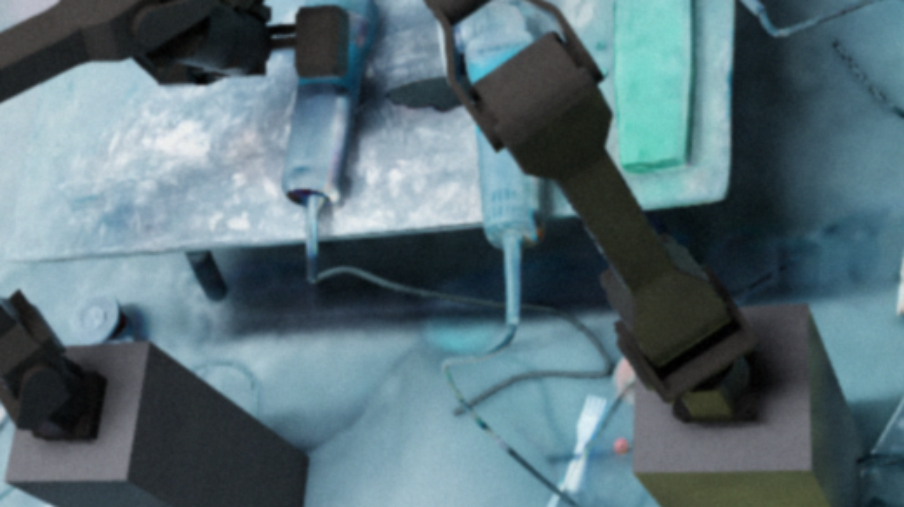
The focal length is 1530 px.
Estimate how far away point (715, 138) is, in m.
1.33
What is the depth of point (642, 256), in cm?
107.9
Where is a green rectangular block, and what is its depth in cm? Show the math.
Location: (642, 73)
Opposite edges: (614, 76), (694, 76)
Size in pixels = 694 − 614 = 80 px
True size ≈ 7.2 cm
Distance = focal length × true size / size in pixels = 1530 × 7.2 / 80 = 137.7 cm
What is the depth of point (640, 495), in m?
1.61
